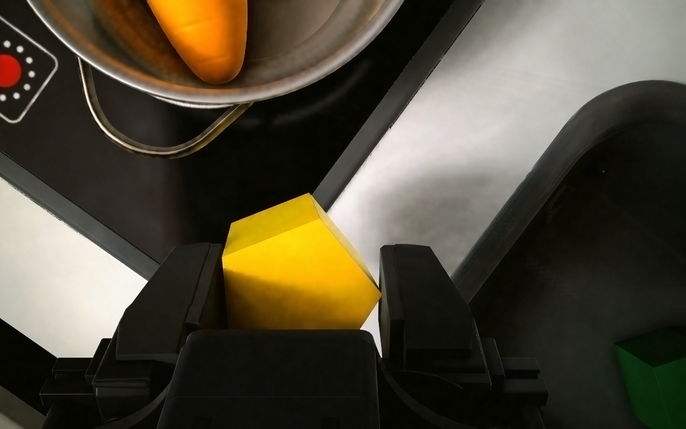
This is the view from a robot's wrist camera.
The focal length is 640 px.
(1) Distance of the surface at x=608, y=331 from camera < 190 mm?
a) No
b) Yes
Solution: a) No
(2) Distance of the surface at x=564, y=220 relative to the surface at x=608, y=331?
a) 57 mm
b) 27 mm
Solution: a) 57 mm
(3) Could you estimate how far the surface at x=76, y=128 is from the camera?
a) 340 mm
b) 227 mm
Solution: b) 227 mm
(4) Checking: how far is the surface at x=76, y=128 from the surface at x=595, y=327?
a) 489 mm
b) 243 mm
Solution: b) 243 mm
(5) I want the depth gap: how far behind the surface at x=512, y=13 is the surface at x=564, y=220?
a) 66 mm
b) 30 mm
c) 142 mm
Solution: a) 66 mm
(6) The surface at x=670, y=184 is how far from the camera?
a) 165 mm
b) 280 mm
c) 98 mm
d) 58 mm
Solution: b) 280 mm
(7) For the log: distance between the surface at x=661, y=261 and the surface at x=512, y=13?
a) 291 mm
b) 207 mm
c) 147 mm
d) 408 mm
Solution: c) 147 mm
